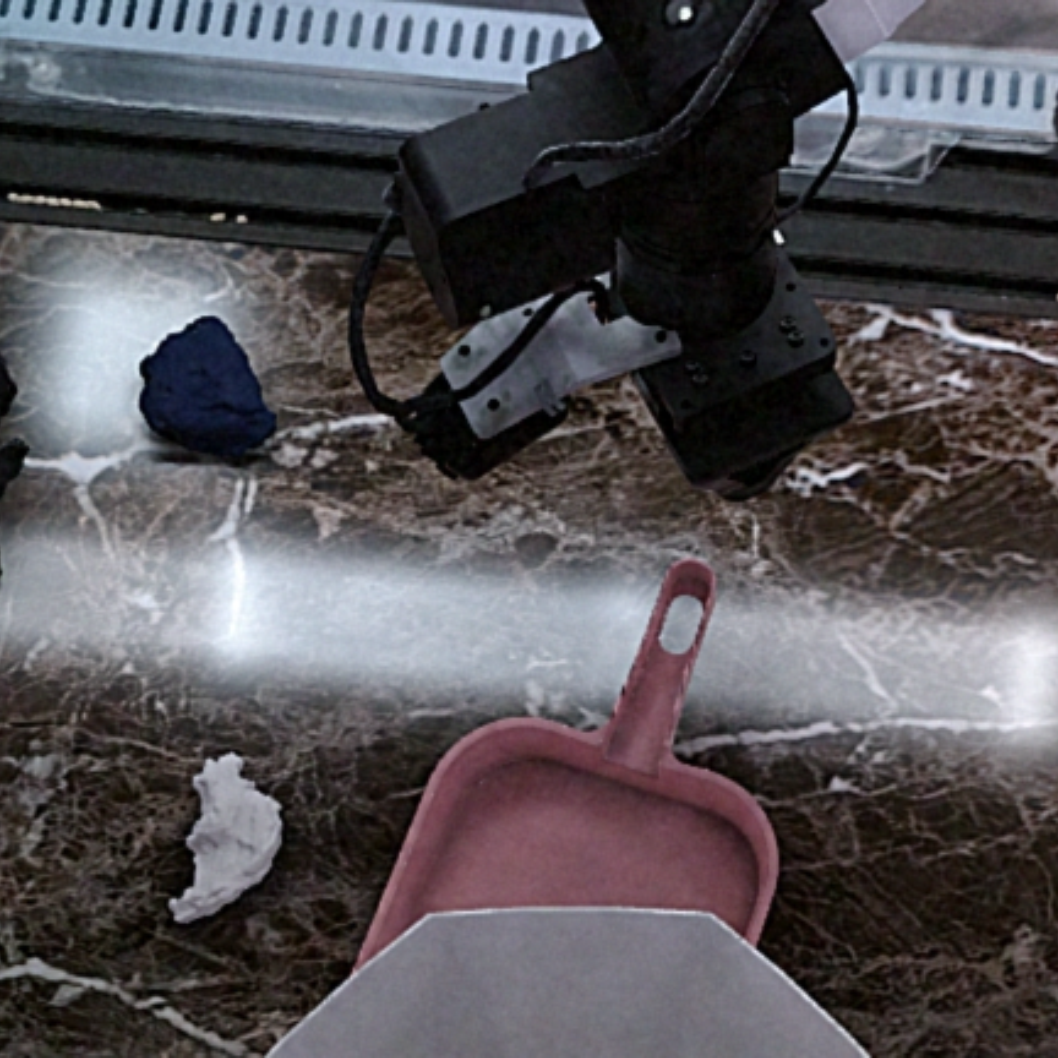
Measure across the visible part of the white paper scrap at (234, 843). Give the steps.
Actual size ≈ 3.4 cm
Edges: (193, 835), (276, 851)
Size in pixels = √((276 - 193)² + (851 - 835)²) = 85 px
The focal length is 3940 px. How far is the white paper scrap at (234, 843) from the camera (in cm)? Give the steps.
Depth = focal length × actual size / size in pixels = 3940 × 3.4 / 85 = 157.6 cm
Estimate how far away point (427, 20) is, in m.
1.702
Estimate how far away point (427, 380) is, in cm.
162.3
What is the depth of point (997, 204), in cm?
166.2
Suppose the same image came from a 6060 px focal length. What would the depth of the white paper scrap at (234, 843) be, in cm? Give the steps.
Depth = focal length × actual size / size in pixels = 6060 × 3.4 / 85 = 242.4 cm
